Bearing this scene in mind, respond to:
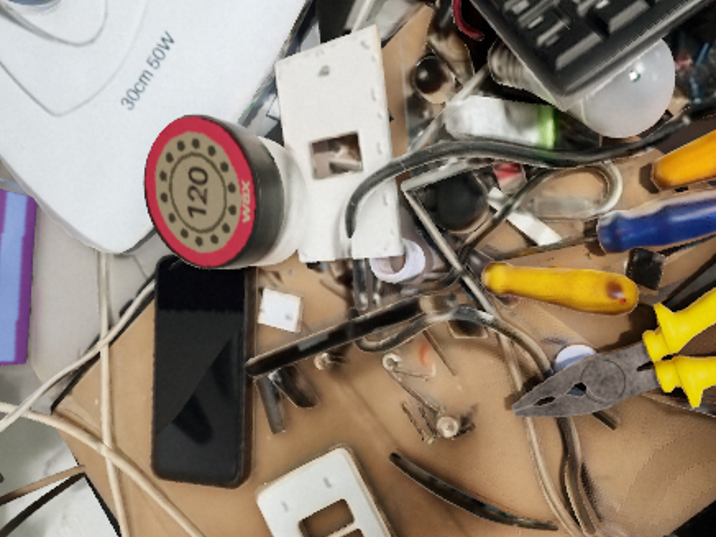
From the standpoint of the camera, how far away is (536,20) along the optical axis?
0.227 meters

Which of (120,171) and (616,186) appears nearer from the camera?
(616,186)

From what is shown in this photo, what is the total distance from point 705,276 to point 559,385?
10.0 centimetres

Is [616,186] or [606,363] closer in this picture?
[606,363]

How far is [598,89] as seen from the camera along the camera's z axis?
22.0 centimetres

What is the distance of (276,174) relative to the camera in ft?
1.047

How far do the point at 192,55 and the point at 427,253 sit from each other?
6.82 inches

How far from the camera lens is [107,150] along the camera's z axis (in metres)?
0.398

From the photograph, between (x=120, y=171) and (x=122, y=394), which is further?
(x=122, y=394)

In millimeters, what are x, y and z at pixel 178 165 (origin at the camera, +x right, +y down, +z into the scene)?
(-84, -54, 341)

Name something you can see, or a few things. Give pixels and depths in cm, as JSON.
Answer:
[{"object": "black smartphone", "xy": [184, 434], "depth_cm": 39.4}]

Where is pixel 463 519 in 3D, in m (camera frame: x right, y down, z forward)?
(0.070, 0.160, 0.287)

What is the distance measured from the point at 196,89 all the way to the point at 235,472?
244 mm

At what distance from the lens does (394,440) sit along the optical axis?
31.7cm

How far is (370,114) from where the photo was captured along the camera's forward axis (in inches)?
11.61

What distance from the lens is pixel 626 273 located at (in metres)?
0.245

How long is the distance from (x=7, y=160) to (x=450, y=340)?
12.98 inches

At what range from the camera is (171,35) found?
0.353m
